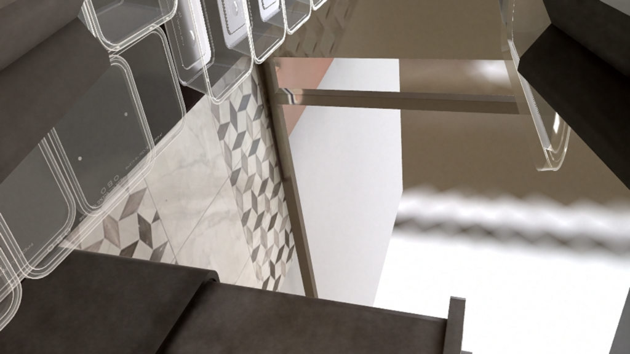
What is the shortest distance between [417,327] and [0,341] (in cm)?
39.9

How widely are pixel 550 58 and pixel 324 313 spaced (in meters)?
0.445

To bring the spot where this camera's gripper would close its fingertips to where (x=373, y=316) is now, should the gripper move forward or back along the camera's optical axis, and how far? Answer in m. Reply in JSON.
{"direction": "forward", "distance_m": 0.389}

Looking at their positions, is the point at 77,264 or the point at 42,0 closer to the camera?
the point at 42,0

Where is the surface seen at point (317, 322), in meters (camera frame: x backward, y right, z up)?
(-0.503, 0.002, -0.139)

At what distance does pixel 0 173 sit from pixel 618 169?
8.1 cm

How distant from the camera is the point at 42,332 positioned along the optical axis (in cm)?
51.4

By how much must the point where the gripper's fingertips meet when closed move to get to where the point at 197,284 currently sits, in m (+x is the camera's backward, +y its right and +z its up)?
(-0.436, -0.122, -0.151)

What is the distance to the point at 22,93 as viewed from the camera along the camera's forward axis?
7.7 centimetres

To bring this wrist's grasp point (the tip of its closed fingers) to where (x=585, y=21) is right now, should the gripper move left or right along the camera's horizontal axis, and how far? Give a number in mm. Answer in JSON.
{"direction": "right", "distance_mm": 42}

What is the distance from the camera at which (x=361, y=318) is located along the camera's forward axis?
503 mm

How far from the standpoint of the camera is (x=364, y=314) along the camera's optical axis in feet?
1.658

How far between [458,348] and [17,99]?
436mm

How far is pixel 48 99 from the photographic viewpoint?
8.1cm

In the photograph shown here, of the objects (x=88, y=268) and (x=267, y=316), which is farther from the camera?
(x=88, y=268)

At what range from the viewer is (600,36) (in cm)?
7.9

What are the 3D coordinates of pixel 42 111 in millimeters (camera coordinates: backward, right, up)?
(-78, -41, 10)

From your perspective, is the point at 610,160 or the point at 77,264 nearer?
the point at 610,160

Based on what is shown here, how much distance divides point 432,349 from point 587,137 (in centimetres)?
42.2

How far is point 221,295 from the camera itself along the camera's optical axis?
1.789 ft

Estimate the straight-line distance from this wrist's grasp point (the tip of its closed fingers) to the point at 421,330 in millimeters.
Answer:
422

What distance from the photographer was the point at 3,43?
7.0 centimetres

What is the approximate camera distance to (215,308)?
531 mm

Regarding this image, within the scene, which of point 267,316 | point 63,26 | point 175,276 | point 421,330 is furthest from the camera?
point 175,276

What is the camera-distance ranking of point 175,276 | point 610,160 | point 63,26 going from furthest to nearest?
1. point 175,276
2. point 63,26
3. point 610,160

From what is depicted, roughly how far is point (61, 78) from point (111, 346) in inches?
18.31

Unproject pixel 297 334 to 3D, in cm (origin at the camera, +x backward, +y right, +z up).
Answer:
(-49.4, -1.6, -14.7)
